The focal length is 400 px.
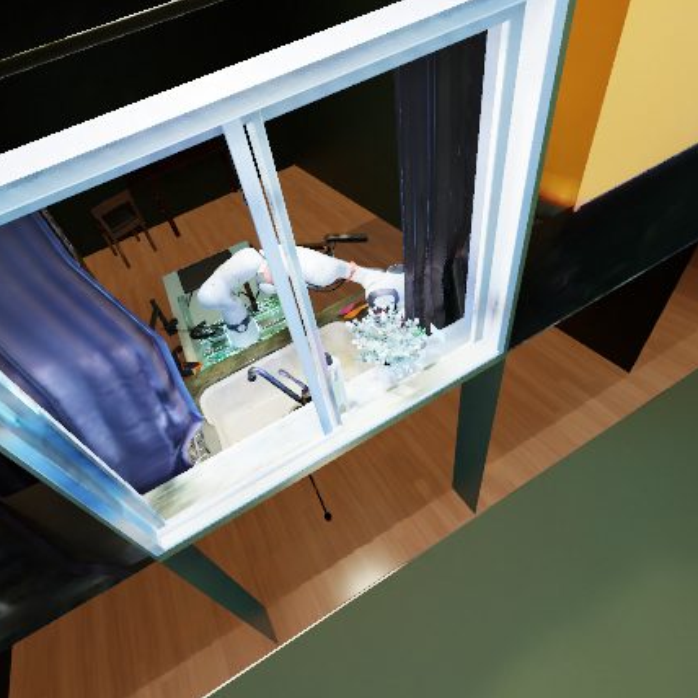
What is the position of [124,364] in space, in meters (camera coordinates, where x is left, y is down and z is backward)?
(0.486, 0.030, -0.787)

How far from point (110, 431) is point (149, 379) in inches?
6.58

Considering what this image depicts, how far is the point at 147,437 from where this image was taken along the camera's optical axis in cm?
95.9

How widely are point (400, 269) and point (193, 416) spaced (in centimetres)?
83.0

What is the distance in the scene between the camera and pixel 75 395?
2.514 ft

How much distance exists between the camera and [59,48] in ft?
1.415

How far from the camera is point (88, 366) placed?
0.734m

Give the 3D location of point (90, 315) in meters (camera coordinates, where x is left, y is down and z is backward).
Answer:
(0.508, -0.066, -0.696)

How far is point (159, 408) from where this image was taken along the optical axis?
93.1 cm

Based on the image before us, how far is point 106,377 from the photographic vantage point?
2.552 ft

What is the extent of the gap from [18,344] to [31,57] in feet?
1.537

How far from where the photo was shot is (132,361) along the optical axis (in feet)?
2.645

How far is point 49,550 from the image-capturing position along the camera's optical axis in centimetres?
96.3

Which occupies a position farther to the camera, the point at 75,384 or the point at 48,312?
the point at 75,384

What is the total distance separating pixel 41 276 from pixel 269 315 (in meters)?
1.404

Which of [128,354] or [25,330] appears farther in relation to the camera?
[128,354]

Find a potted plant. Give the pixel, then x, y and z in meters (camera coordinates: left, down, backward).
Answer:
[390, 359], at (-0.089, 0.018, -1.128)

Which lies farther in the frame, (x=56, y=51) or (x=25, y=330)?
(x=25, y=330)
